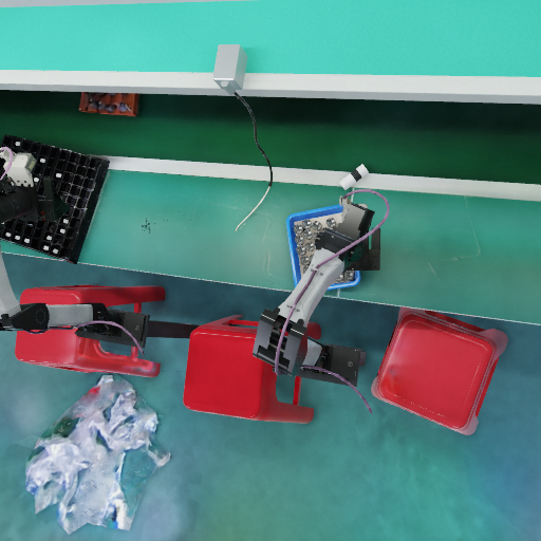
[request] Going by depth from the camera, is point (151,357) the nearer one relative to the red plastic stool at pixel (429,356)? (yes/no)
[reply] no
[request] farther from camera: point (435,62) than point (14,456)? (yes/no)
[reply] no
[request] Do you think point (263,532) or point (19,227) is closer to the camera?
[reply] point (19,227)
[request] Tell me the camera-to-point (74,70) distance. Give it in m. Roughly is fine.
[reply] 1.2 m
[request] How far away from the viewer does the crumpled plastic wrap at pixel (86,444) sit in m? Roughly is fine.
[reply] 2.5 m
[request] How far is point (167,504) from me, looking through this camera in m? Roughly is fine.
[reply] 2.4 m
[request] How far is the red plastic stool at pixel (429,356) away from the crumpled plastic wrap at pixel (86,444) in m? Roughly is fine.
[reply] 1.6 m
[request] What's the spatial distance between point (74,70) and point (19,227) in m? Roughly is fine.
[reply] 0.8 m
